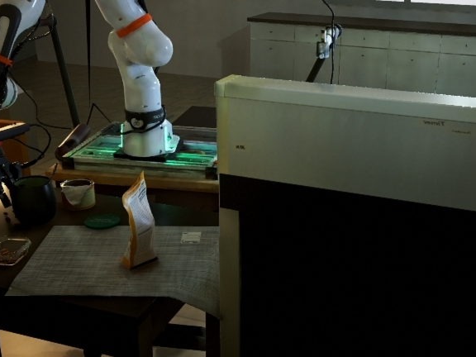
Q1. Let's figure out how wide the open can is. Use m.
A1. The open can is approximately 0.08 meters in width.

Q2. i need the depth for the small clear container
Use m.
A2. From the lens, the small clear container is about 1.33 meters away.

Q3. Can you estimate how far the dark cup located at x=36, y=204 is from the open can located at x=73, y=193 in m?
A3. distance from the open can located at x=73, y=193 to the dark cup located at x=36, y=204 is roughly 0.12 meters

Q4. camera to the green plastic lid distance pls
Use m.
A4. The range from the camera to the green plastic lid is 1.55 meters.

